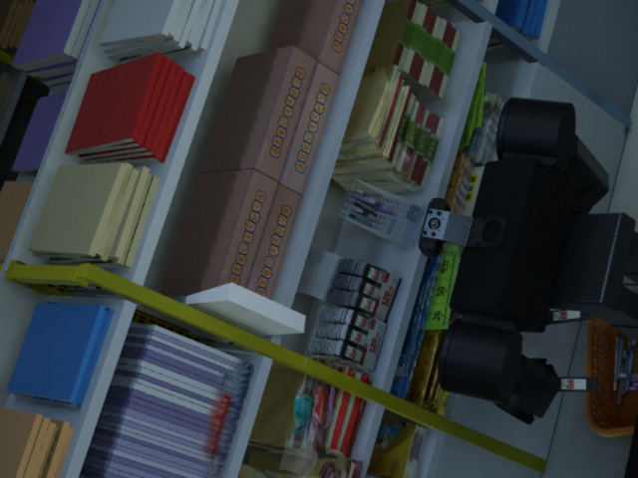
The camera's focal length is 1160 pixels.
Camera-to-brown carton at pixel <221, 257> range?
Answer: 2.31 meters
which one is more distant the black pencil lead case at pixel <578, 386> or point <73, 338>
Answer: the black pencil lead case at pixel <578, 386>
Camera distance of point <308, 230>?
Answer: 2.38 meters
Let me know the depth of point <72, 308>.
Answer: 2.18 meters
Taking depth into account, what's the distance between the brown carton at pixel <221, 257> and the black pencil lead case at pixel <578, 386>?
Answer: 0.88 meters
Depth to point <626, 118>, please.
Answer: 3.06 meters
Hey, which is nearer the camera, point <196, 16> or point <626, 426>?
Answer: point <196, 16>
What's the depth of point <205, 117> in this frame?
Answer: 2.61 meters
